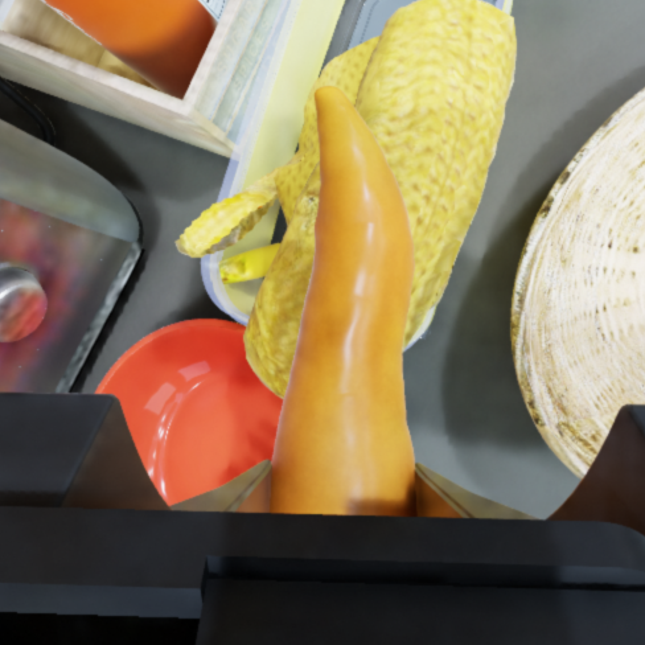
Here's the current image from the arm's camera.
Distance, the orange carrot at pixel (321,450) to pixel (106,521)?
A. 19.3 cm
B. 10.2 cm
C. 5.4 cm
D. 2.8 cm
B. 10.2 cm
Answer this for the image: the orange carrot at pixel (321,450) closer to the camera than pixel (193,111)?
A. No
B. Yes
B. Yes
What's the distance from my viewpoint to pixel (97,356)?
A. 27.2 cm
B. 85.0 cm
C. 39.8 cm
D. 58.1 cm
C. 39.8 cm
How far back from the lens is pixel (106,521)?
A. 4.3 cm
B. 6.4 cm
A. 4.3 cm
